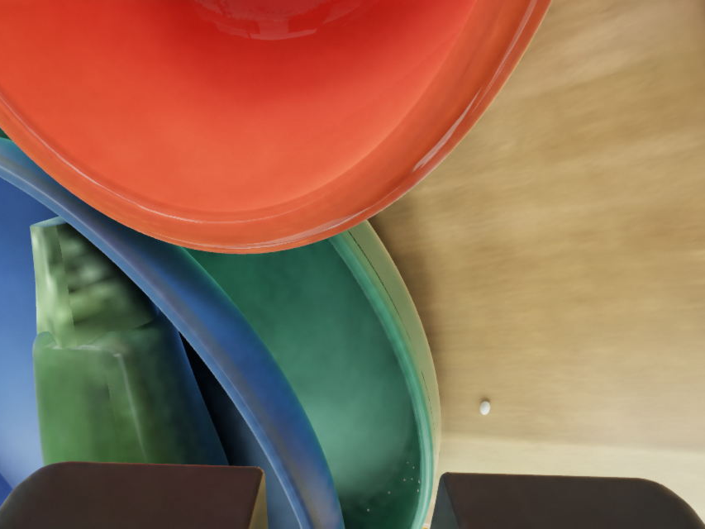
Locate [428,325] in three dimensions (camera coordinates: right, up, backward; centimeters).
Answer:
(1.9, -1.5, -14.6)

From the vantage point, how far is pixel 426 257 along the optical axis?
137 mm

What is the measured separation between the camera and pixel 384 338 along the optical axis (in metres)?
0.15

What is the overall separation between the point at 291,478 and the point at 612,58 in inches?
3.60

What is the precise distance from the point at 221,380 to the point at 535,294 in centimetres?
6.8

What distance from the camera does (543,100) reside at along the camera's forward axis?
108mm

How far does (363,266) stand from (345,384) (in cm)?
5.8

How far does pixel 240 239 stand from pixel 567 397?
0.295 ft

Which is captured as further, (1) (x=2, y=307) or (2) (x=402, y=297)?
(1) (x=2, y=307)

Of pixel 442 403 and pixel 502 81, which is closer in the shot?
pixel 502 81

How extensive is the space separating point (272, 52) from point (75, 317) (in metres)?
0.06

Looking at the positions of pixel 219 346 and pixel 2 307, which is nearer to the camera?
pixel 219 346

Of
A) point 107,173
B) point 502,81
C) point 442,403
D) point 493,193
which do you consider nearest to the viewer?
point 502,81

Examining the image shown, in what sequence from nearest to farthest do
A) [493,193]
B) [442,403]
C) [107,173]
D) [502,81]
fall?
[502,81] < [107,173] < [493,193] < [442,403]

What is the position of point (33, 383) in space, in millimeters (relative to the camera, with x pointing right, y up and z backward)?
(-98, -37, -178)

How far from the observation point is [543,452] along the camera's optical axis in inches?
5.83

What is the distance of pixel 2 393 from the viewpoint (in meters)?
0.19

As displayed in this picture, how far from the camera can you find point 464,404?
0.15 m

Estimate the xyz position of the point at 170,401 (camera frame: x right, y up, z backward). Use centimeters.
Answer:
(-3.7, -2.7, -11.8)

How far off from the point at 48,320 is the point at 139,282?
25 mm

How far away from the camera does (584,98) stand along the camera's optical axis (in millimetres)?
105

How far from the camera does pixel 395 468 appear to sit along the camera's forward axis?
0.17m

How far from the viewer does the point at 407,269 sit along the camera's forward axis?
0.14 meters
